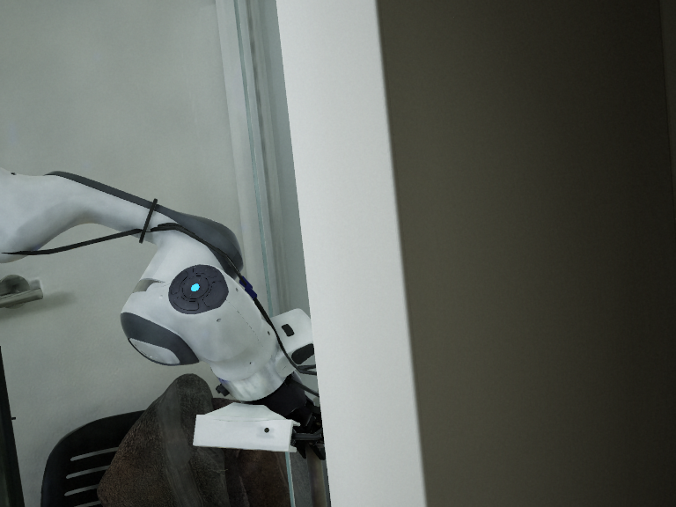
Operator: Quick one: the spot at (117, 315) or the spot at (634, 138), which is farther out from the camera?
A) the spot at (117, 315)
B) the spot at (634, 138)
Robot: A)
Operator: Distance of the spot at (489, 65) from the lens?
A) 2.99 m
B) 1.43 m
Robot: B)
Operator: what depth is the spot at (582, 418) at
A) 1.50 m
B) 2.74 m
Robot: A)
